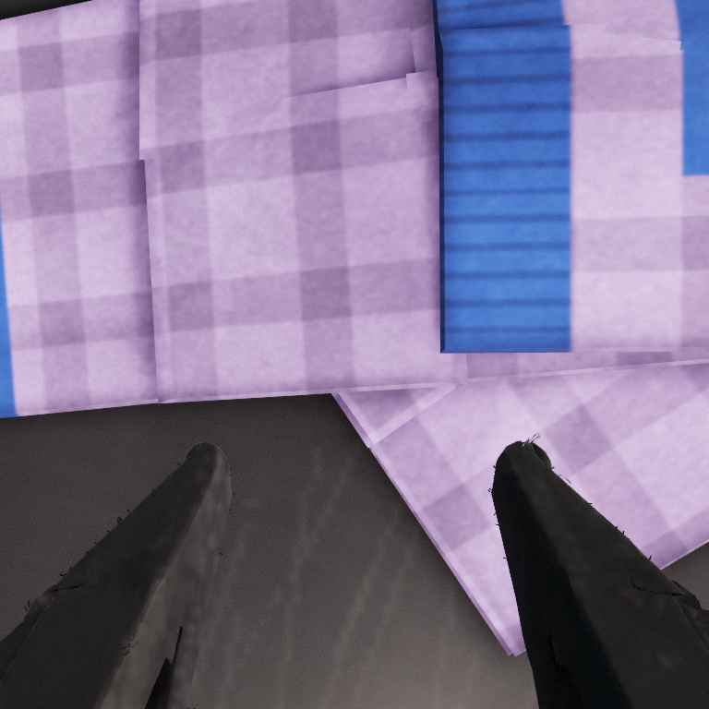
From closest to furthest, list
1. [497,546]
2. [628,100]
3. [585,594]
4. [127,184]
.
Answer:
[585,594] → [628,100] → [497,546] → [127,184]

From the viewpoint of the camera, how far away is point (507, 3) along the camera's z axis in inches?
8.03

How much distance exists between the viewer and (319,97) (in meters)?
0.215

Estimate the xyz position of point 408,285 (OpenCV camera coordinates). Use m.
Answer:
(0.014, -0.018, 0.207)

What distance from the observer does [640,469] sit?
208 millimetres

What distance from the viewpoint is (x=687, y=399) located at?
20.5 cm

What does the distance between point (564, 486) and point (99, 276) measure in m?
0.180

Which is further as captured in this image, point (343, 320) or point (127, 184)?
point (127, 184)

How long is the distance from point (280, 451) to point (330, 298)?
0.053m

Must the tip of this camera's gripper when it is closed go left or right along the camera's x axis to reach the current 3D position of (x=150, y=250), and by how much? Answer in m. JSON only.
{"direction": "left", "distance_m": 0.060}

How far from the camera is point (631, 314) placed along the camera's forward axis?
0.649ft

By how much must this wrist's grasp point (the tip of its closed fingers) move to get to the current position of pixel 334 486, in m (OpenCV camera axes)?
(-0.007, 0.026, 0.123)

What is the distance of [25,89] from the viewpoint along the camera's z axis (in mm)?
243

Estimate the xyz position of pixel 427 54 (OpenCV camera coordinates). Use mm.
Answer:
(20, -80, 209)

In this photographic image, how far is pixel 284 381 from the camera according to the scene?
21.5cm

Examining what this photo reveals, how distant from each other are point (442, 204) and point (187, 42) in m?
0.092

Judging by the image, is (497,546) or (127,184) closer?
(497,546)

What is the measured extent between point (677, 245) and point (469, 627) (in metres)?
0.122

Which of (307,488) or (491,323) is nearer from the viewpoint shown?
(491,323)

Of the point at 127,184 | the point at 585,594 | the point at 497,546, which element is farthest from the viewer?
the point at 127,184

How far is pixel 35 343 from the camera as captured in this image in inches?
9.45

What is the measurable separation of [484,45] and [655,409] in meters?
0.104

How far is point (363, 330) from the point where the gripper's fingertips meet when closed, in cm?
10.1

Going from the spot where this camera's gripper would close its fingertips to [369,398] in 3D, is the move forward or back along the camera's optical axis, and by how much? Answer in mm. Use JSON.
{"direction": "forward", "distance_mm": 106}

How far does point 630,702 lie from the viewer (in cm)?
6.9

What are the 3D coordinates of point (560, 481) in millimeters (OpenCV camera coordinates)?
(26, 16, 99)

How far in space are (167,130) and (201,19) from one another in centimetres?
3.4
